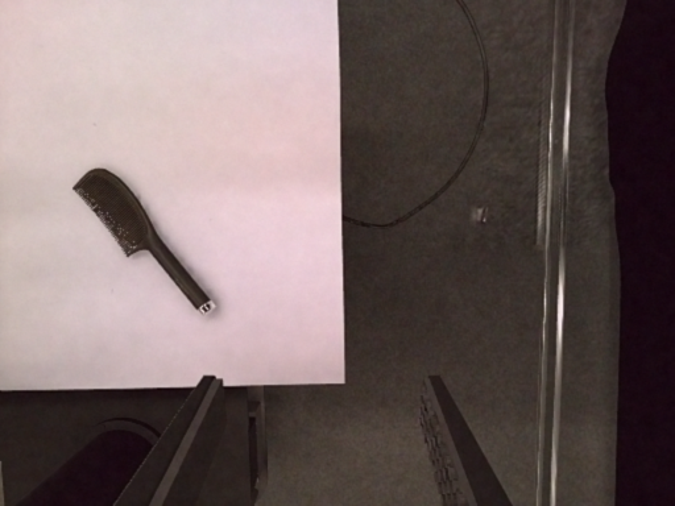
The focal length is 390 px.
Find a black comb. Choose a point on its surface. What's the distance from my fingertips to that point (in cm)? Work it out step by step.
Where the fingertips would meet: pixel (323, 381), depth ≈ 15.7 cm
Black comb: pixel (110, 190), depth ≈ 44.8 cm
Ahead = object depth - fingertip depth = 44.8 - 15.7 = 29.1 cm
Right of the fingertips ≈ -25.7 cm
Down from the fingertips ≈ -12.4 cm
Straight-line distance = sqrt(ahead^2 + right^2 + down^2) = sqrt(29.1^2 + (-25.7)^2 + (-12.4)^2) = 40.8 cm
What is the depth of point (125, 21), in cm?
44.2
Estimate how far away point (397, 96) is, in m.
1.06
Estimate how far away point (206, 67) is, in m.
0.44
